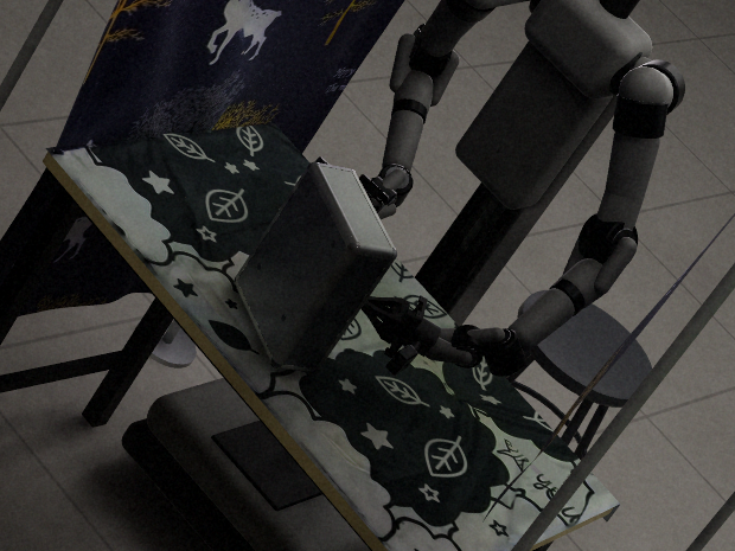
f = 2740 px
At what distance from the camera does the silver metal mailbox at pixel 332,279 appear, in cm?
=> 443
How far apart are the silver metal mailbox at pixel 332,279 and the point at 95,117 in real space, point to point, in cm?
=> 57
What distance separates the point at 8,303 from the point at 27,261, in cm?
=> 9
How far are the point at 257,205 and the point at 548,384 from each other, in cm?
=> 170
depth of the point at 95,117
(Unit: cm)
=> 471
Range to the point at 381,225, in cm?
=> 448
